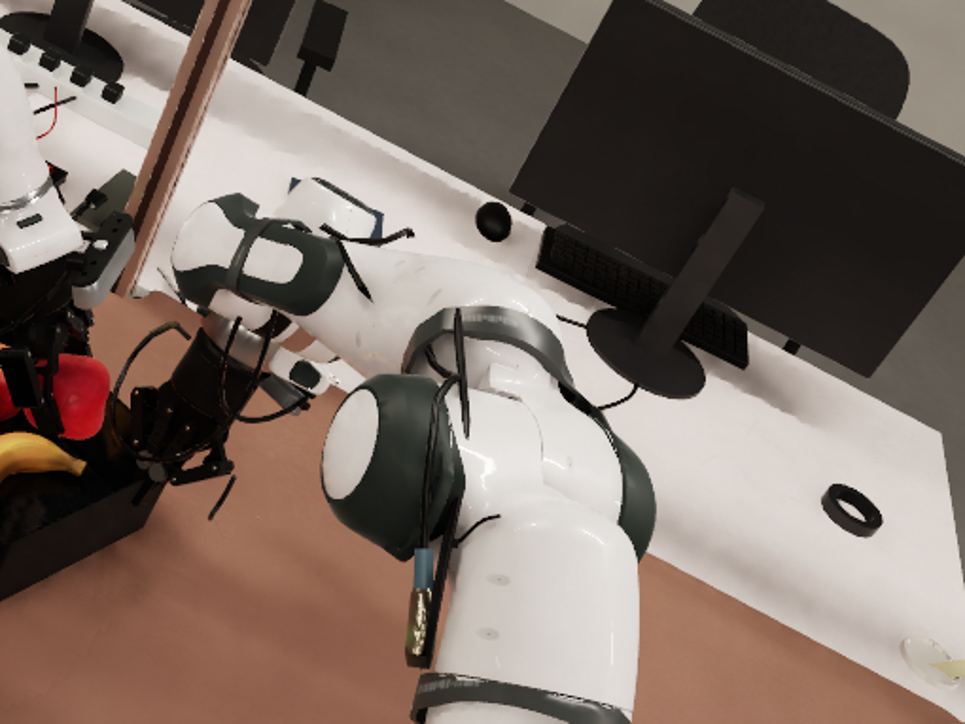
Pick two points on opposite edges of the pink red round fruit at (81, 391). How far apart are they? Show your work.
True span ~ 7.7 cm
Opposite edges: (81, 355), (81, 439)
Apparent span = 439 - 355 = 84 px
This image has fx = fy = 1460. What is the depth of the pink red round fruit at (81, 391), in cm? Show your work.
Distance = focal length * true span / apparent span = 1460 * 7.7 / 84 = 133.8 cm
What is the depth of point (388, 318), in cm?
98.8
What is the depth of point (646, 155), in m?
2.077
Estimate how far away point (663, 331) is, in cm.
217.5
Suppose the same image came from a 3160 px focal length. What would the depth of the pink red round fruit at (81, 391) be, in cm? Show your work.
Distance = focal length * true span / apparent span = 3160 * 7.7 / 84 = 289.7 cm
